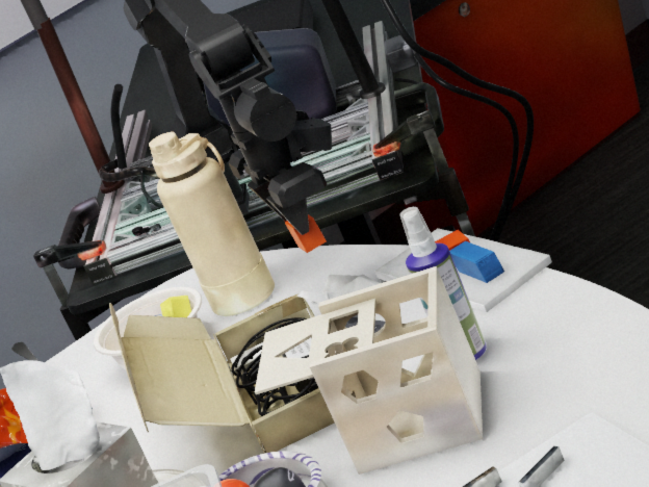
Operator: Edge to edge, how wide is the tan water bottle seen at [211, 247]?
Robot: about 0.09 m
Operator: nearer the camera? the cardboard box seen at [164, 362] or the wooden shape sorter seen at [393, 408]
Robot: the wooden shape sorter
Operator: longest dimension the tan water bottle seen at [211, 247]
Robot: about 0.21 m
